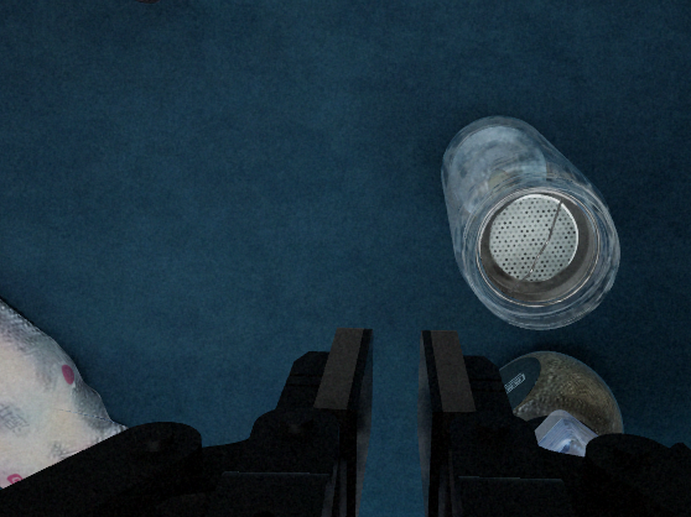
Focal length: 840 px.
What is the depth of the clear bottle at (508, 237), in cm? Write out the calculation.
Physical size ~ 6.4 cm
Edges: (465, 280), (577, 169)
Size in pixels = sqrt((577 - 465)**2 + (280 - 169)**2) = 158 px
Depth = focal length * physical size / size in pixels = 840 * 6.4 / 158 = 34.0 cm
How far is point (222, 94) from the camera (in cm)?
49.1
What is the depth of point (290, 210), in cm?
51.1
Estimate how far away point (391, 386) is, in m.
0.545
